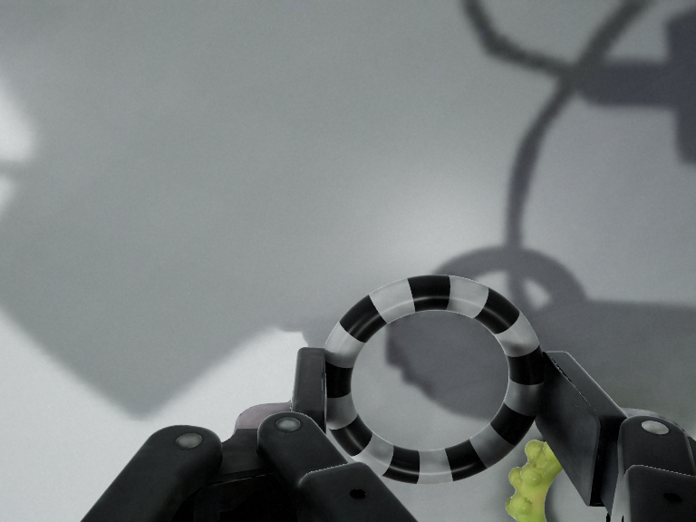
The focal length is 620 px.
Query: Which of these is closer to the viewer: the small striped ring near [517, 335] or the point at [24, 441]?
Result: the small striped ring near [517, 335]
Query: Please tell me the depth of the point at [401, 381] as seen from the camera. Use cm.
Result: Its depth is about 21.0 cm.
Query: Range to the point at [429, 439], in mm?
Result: Its depth is about 216 mm.
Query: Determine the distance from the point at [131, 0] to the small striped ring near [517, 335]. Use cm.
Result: 14.2 cm or so.
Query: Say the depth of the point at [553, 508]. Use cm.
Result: The point at [553, 508] sits about 22.4 cm away.
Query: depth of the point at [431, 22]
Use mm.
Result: 180 mm or so.
